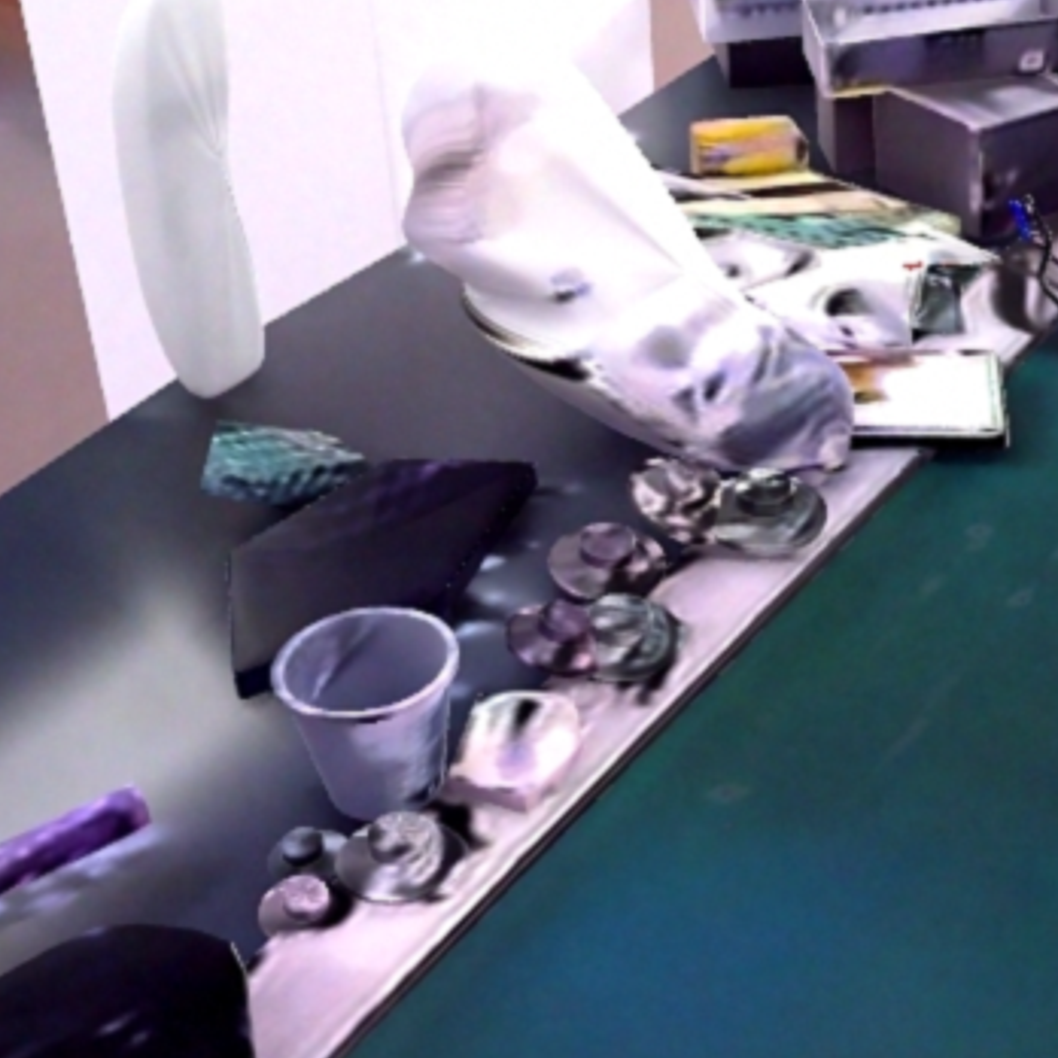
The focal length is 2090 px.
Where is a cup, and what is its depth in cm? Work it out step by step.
Location: (338, 682)
Opposite edges: (364, 608), (364, 820)
Apparent size = 820 − 608 = 212 px
True size ≈ 7.7 cm
Distance = focal length × true size / apparent size = 2090 × 7.7 / 212 = 75.9 cm
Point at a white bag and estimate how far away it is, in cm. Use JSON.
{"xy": [621, 269], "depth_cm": 94.6}
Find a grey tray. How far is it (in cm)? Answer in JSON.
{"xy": [913, 25], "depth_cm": 124.8}
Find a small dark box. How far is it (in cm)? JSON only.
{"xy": [989, 120], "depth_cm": 111.2}
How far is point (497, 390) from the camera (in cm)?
103.4
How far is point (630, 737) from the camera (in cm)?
78.3
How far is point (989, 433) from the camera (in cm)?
94.2
